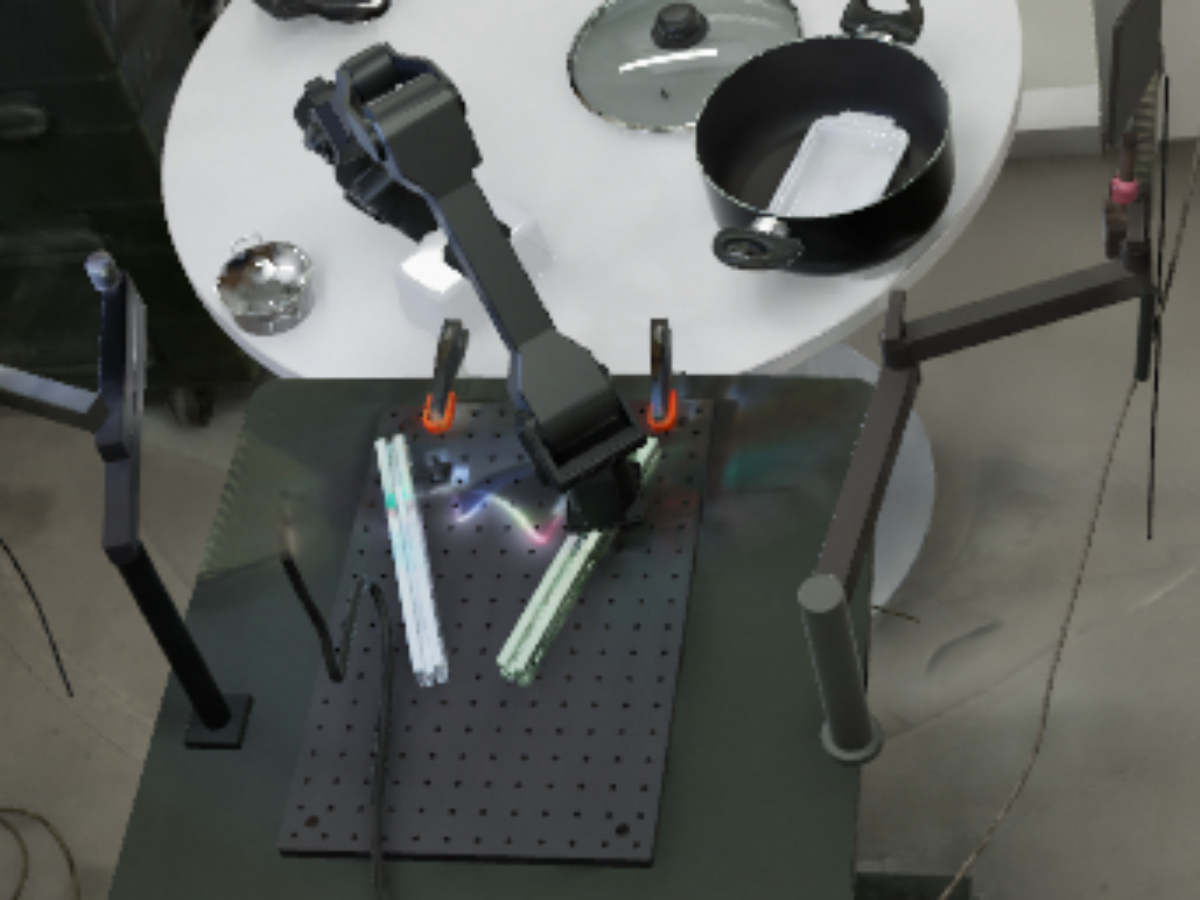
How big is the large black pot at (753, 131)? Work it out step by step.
Real size ≈ 24.6 cm
Opposite edges: (696, 160), (950, 114)
Apparent size = √((950 - 696)² + (160 - 114)²) = 258 px
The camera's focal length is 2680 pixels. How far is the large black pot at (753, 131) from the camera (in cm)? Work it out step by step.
Distance = focal length × real size / apparent size = 2680 × 24.6 / 258 = 255.5 cm
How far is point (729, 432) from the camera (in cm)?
232.2
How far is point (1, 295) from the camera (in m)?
3.475
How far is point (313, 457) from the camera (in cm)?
241.1
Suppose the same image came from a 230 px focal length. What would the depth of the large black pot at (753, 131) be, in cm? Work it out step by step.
Distance = focal length × real size / apparent size = 230 × 24.6 / 258 = 21.9 cm
